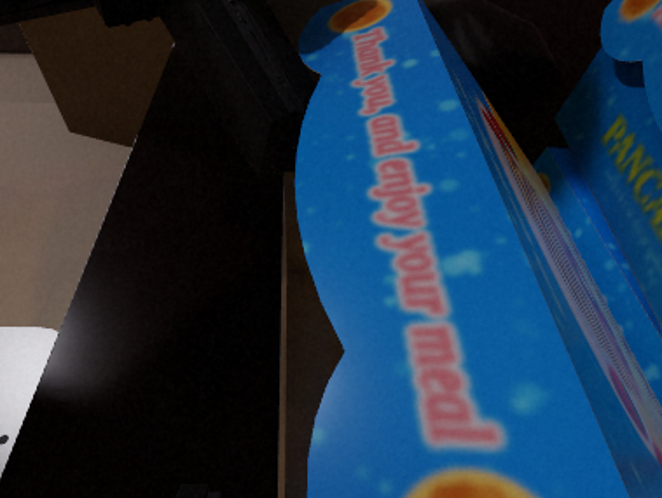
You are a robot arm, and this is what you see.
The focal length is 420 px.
### Farther one, the spot at (512, 266) or the spot at (241, 124)? Reply in plain English.
As for the spot at (512, 266) and the spot at (241, 124), the farther away is the spot at (241, 124).

### How far does the spot at (552, 151) lie from the point of view of this shot in inches? Reply in plain English.
The estimated depth of the spot at (552, 151) from the camera is 8.5 inches.

### Tell me if the spot at (524, 456) is beyond 3.4 inches from the camera. (Y/N)
N.

